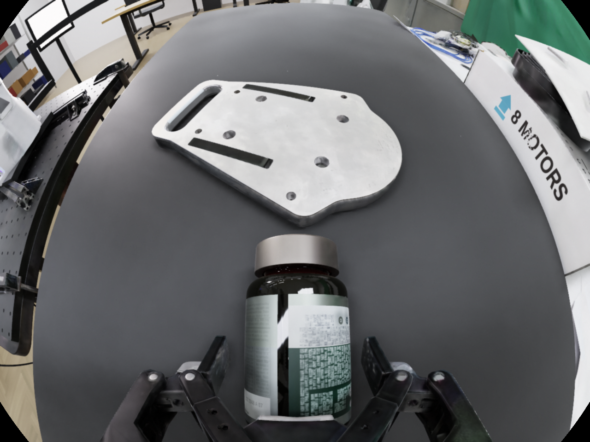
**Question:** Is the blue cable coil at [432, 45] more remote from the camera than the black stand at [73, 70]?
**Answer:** no

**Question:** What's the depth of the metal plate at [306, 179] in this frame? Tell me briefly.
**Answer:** Somewhere near 0.202 m.

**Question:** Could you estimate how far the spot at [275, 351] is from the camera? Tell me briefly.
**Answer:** It's roughly 0.104 m from the lens.

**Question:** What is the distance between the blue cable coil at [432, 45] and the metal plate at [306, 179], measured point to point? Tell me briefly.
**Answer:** They're about 0.674 m apart.

